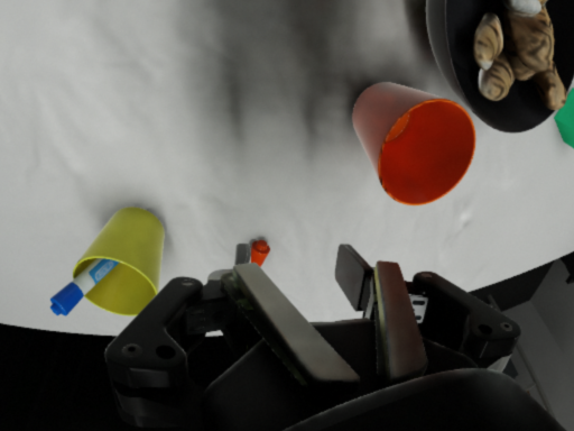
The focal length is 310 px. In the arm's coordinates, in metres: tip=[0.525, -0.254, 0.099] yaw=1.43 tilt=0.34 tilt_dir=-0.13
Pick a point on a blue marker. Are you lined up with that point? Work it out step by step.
Blue marker: pixel (101, 272)
Going straight down, the gripper lands at: (275, 163)
Error right in the image ≈ -0.149 m
Error up in the image ≈ -0.069 m
Image right, in the arm's axes = (cos(yaw), sin(yaw)) = (cos(1.43), sin(1.43)) = (0.140, 0.990)
Image up, in the arm's axes = (-sin(yaw), cos(yaw)) = (-0.990, 0.140)
Move = error right × image right + error up × image up = -0.149 × (0.140, 0.990) + (-0.069) × (-0.990, 0.140) = (0.047, -0.157) m
Goal = tip + move = (0.525, -0.254) + (0.047, -0.157) = (0.572, -0.411) m
Length of the move = √(0.047² + (-0.157)²) = 0.164 m
Lined up (within 0.02 m)? 0.164 ≥ 0.02, so no
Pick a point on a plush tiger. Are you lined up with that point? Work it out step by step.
Plush tiger: pixel (522, 60)
Going straight down, the gripper lands at: (275, 163)
Error right in the image ≈ 0.181 m
Error up in the image ≈ 0.132 m
Image right, in the arm's axes = (cos(yaw), sin(yaw)) = (cos(1.43), sin(1.43)) = (0.140, 0.990)
Image up, in the arm's axes = (-sin(yaw), cos(yaw)) = (-0.990, 0.140)
Move = error right × image right + error up × image up = 0.181 × (0.140, 0.990) + 0.132 × (-0.990, 0.140) = (-0.105, 0.198) m
Goal = tip + move = (0.525, -0.254) + (-0.105, 0.198) = (0.420, -0.056) m
Length of the move = √((-0.105)² + 0.198²) = 0.224 m
Lined up (within 0.02 m)? 0.224 ≥ 0.02, so no
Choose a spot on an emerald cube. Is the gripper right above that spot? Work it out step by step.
Emerald cube: pixel (573, 120)
Going straight down, the gripper lands at: (275, 163)
Error right in the image ≈ 0.346 m
Error up in the image ≈ 0.093 m
Image right, in the arm's axes = (cos(yaw), sin(yaw)) = (cos(1.43), sin(1.43)) = (0.140, 0.990)
Image up, in the arm's axes = (-sin(yaw), cos(yaw)) = (-0.990, 0.140)
Move = error right × image right + error up × image up = 0.346 × (0.140, 0.990) + 0.093 × (-0.990, 0.140) = (-0.044, 0.356) m
Goal = tip + move = (0.525, -0.254) + (-0.044, 0.356) = (0.481, 0.102) m
Length of the move = √((-0.044)² + 0.356²) = 0.359 m
Lined up (within 0.02 m)? 0.359 ≥ 0.02, so no
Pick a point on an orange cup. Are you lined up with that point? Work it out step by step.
Orange cup: pixel (409, 129)
Going straight down, the gripper lands at: (275, 163)
Error right in the image ≈ 0.116 m
Error up in the image ≈ 0.044 m
Image right, in the arm's axes = (cos(yaw), sin(yaw)) = (cos(1.43), sin(1.43)) = (0.140, 0.990)
Image up, in the arm's axes = (-sin(yaw), cos(yaw)) = (-0.990, 0.140)
Move = error right × image right + error up × image up = 0.116 × (0.140, 0.990) + 0.044 × (-0.990, 0.140) = (-0.027, 0.121) m
Goal = tip + move = (0.525, -0.254) + (-0.027, 0.121) = (0.498, -0.133) m
Length of the move = √((-0.027)² + 0.121²) = 0.124 m
Lined up (within 0.02 m)? 0.124 ≥ 0.02, so no
